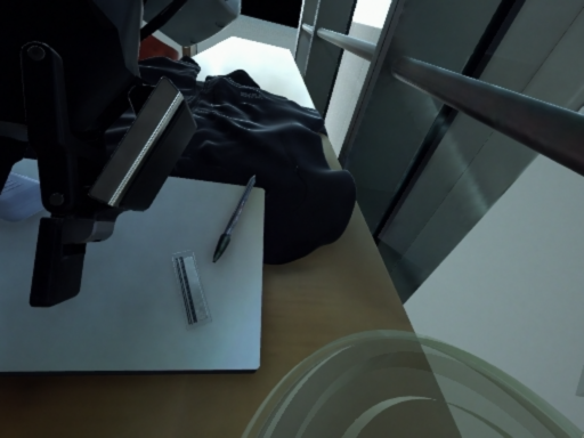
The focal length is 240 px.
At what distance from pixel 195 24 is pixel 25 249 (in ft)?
0.69

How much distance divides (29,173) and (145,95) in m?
0.23

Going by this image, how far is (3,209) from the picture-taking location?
0.603ft

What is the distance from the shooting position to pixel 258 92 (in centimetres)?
55.9

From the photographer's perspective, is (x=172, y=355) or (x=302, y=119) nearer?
(x=172, y=355)

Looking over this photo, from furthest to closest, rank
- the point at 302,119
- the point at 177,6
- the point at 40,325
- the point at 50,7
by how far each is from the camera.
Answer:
the point at 302,119 > the point at 40,325 > the point at 177,6 > the point at 50,7

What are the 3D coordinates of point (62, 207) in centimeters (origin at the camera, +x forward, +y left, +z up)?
(9.8, 9.4, 0.5)

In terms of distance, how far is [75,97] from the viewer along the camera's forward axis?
0.10m

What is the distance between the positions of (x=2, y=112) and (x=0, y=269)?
0.14 m

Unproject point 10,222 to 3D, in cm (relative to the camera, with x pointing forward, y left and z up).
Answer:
(19.6, 22.9, -0.3)

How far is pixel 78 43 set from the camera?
0.10m

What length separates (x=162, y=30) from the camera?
18.1 cm

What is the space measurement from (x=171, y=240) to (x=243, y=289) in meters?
0.08

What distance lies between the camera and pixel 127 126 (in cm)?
34.9

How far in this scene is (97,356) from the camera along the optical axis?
0.14 m

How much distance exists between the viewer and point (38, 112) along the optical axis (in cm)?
9.4

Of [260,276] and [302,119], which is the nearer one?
[260,276]
